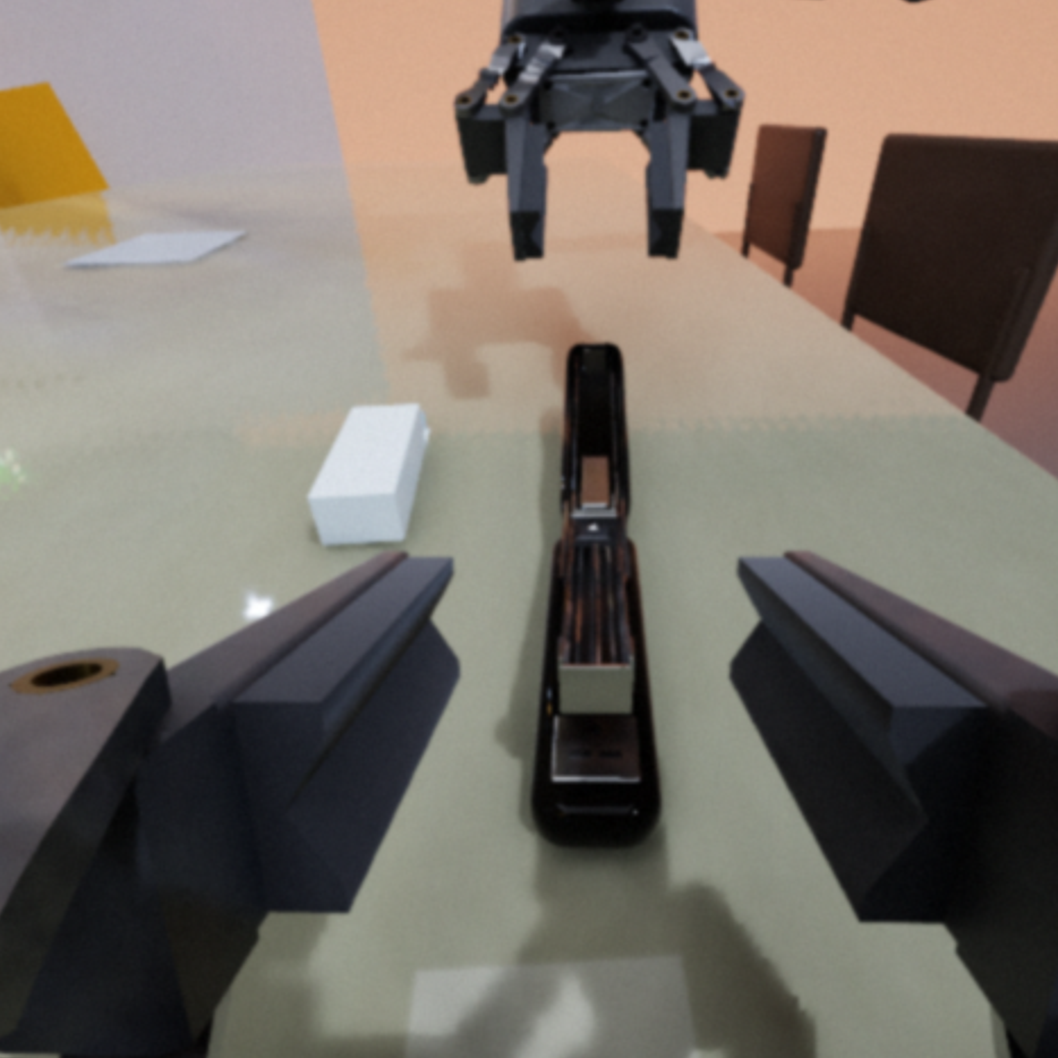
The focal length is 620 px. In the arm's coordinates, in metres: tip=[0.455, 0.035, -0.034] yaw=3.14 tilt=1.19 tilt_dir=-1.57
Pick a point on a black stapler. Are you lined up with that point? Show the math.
Black stapler: pixel (608, 658)
Spot straight below the gripper: (593, 765)
Gap right in the image ≈ 0.003 m
Gap up in the image ≈ 0.018 m
Image right, in the arm's axes = (cos(yaw), sin(yaw)) = (cos(3.14), sin(3.14)) = (-1.000, 0.002)
Image up, in the arm's axes = (-sin(yaw), cos(yaw)) = (-0.002, -1.000)
Move = gap right · image right + gap up · image up = 0.003 · (-1.000, 0.002) + 0.018 · (-0.002, -1.000) = (-0.003, -0.018) m
Target = tip + move = (0.455, 0.035) + (-0.003, -0.018) = (0.452, 0.017) m
Length of the move = √((-0.003)² + (-0.018)²) = 0.018 m
Lined up (within 0.02 m)? 0.018 < 0.02, so yes
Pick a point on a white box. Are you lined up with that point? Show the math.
White box: pixel (388, 445)
Spot straight below the gripper: (593, 765)
Gap right in the image ≈ -0.078 m
Gap up in the image ≈ 0.142 m
Image right, in the arm's axes = (cos(yaw), sin(yaw)) = (cos(3.14), sin(3.14)) = (-1.000, 0.002)
Image up, in the arm's axes = (-sin(yaw), cos(yaw)) = (-0.002, -1.000)
Move = gap right · image right + gap up · image up = -0.078 · (-1.000, 0.002) + 0.142 · (-0.002, -1.000) = (0.078, -0.142) m
Target = tip + move = (0.455, 0.035) + (0.078, -0.142) = (0.533, -0.107) m
Length of the move = √(0.078² + (-0.142)²) = 0.162 m
Lined up (within 0.02 m)? 0.162 ≥ 0.02, so no
